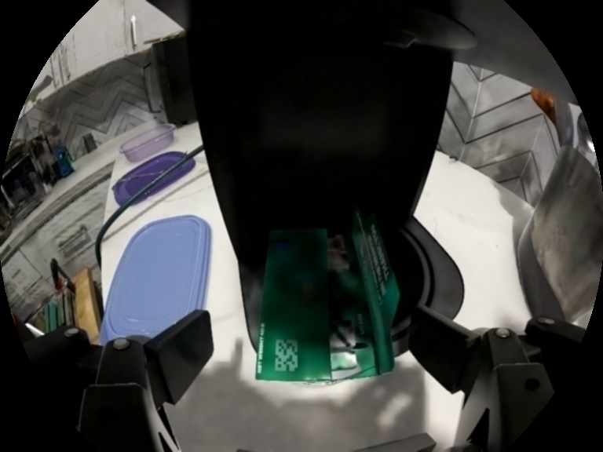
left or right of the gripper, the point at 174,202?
Left.
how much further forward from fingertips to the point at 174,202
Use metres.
Approx. 0.162 m.
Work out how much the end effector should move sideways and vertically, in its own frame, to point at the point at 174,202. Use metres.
Left: 0.183 m and up: 0.087 m.
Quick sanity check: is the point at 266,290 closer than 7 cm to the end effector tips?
Yes.
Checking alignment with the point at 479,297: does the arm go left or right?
Right.
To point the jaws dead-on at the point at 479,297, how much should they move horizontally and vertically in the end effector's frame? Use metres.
Right: 0.164 m and down: 0.020 m.
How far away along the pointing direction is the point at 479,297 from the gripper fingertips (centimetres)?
Approx. 5.1 cm.
